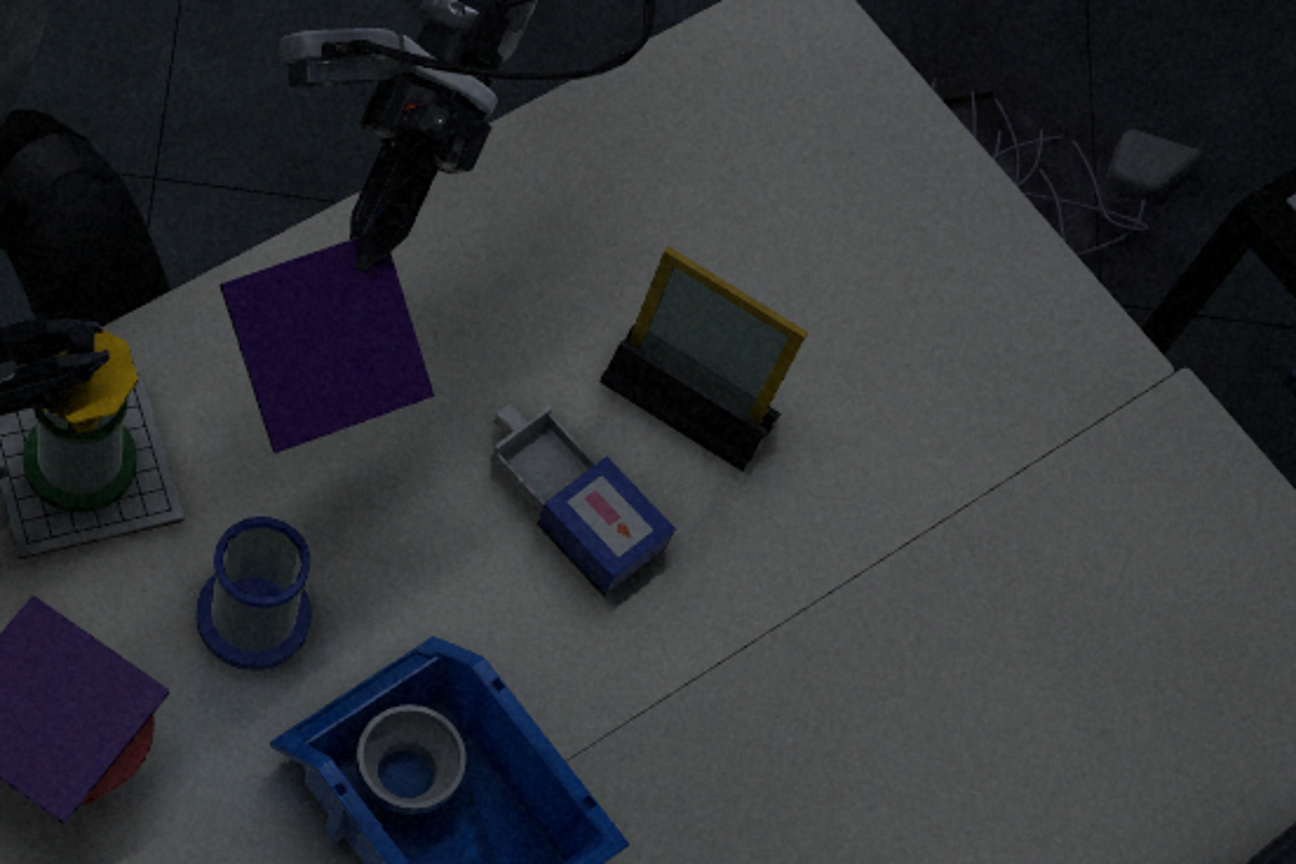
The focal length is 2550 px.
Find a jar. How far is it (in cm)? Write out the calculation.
Position in the image: (261, 569)
Edge pixels: (199, 594), (306, 594)
Size in the image = 306 - 199 = 107 px
True size ≈ 6.6 cm
Distance = focal length × true size / size in the image = 2550 × 6.6 / 107 = 157.3 cm
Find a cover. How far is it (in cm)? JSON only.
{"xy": [29, 710], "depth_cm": 143.4}
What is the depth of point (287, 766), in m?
1.52
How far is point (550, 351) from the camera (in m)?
1.66
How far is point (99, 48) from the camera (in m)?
2.62
